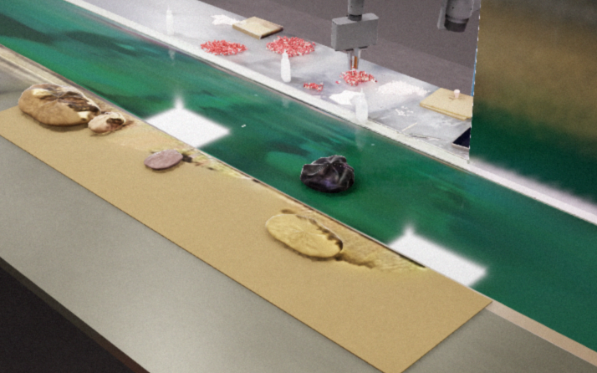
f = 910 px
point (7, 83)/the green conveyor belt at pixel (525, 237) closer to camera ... The green conveyor belt at pixel (525, 237).
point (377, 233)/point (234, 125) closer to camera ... Point (377, 233).
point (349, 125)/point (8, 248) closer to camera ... Point (8, 248).
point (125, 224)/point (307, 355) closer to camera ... Point (307, 355).
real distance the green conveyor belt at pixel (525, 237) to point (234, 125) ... 2.9ft.
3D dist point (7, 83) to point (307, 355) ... 5.0ft.
